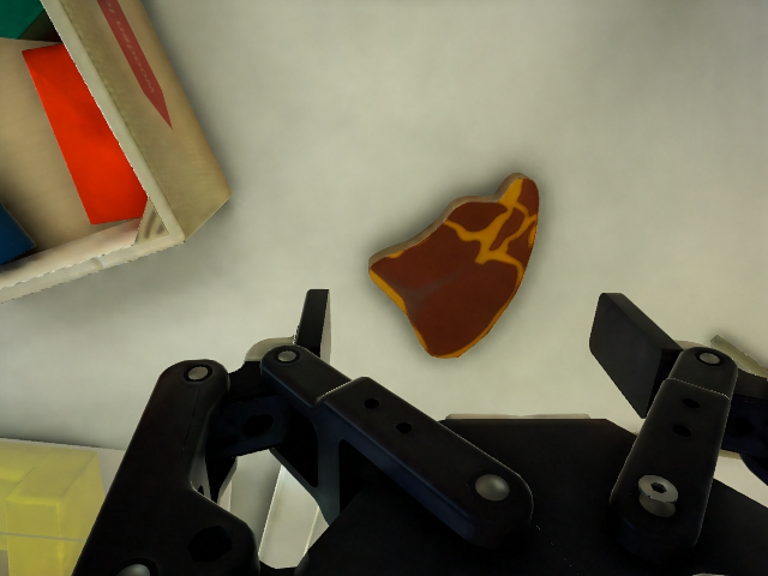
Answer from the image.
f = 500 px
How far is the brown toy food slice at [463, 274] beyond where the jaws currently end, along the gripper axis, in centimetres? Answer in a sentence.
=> Projected onto the approach axis, the distance from the fingertips to the brown toy food slice at [463, 274] comes to 5.3 cm.
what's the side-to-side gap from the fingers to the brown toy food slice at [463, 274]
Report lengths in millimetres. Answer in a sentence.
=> The left-right offset of the brown toy food slice at [463, 274] with respect to the end effector is 13 mm right.
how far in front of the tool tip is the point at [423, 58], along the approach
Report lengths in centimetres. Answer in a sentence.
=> In the pointing direction, the distance still to close between the jaws and the point at [423, 58] is 6.5 cm.
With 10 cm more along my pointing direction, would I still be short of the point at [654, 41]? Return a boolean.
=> False
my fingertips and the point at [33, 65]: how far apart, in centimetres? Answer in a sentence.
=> Measured at the fingertips, my distance to the point at [33, 65] is 16.1 cm.
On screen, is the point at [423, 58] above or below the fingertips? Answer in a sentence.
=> The point at [423, 58] appears above the fingertips in the picture.
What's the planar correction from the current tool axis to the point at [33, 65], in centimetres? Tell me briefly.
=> It's 14.0 cm left and 7.4 cm up.
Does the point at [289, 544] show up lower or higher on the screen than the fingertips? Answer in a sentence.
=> In the image, the point at [289, 544] appears lower than the fingertips.
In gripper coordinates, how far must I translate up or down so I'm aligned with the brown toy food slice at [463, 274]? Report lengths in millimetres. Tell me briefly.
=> Shift 13 mm down.
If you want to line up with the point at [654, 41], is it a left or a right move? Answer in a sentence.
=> In this image, the point at [654, 41] sits on the gripper's right.
